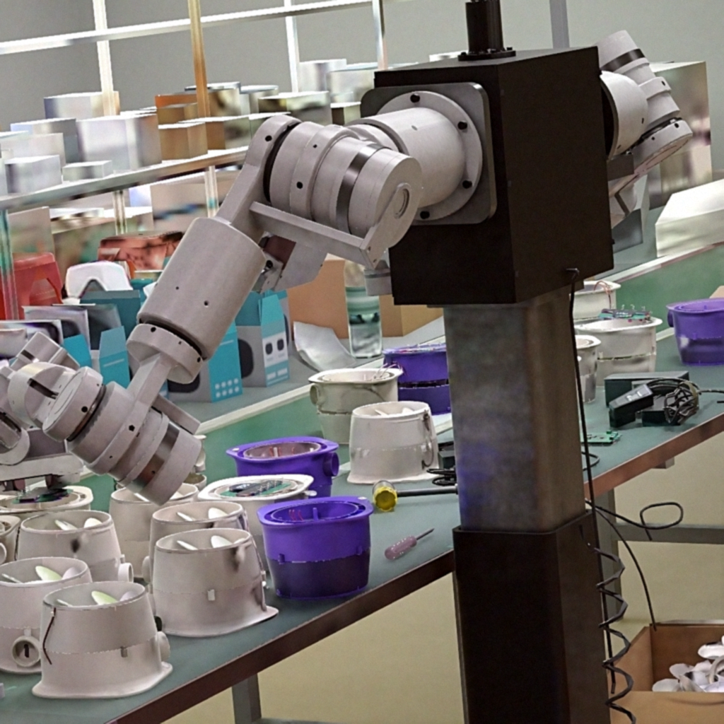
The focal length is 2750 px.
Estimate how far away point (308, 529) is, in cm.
329.5
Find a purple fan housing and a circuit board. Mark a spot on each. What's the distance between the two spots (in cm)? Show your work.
Purple fan housing: at (297, 539), depth ≈ 330.1 cm
Circuit board: at (52, 493), depth ≈ 359.6 cm
Gap in the image plane ≈ 32.9 cm
Depth gap = 359.6 − 330.1 = 29.5 cm
Straight-line distance = √(gap in the image plane² + depth gap²) = √(32.9² + 29.5²) = 44.2 cm
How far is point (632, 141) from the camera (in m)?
3.615
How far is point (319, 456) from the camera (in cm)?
374.5
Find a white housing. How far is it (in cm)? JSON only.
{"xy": [208, 566], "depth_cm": 319.1}
